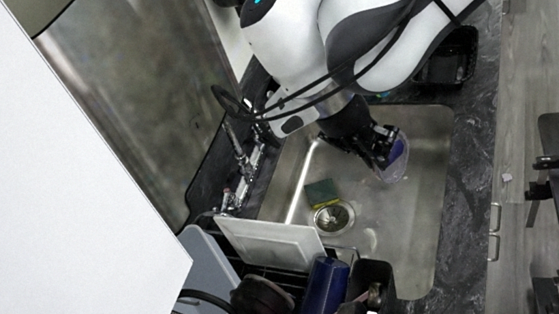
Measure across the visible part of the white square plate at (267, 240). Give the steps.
True size ≈ 17.6 cm
Edges: (229, 240), (325, 251)
Size in pixels = √((325 - 229)² + (251 - 240)²) = 97 px
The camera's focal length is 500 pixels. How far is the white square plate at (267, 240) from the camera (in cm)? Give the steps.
Depth = focal length × true size / size in pixels = 500 × 17.6 / 97 = 90.7 cm
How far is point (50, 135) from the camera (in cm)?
36.3
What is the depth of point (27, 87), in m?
0.34
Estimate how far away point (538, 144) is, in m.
2.06
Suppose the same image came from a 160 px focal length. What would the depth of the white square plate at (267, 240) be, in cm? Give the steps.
Depth = focal length × true size / size in pixels = 160 × 17.6 / 97 = 29.0 cm
